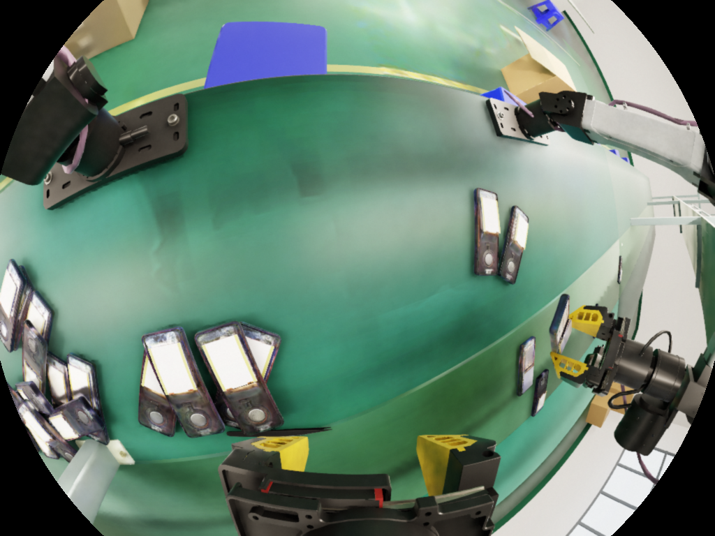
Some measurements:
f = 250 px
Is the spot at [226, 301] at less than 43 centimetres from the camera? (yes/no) Yes.
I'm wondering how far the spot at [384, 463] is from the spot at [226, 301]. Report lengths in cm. 30.8
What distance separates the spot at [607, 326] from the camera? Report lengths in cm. 19.6
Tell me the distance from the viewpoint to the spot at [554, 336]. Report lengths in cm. 19.9
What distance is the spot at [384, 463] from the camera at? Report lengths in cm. 29.0
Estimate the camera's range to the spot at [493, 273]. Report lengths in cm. 32.2
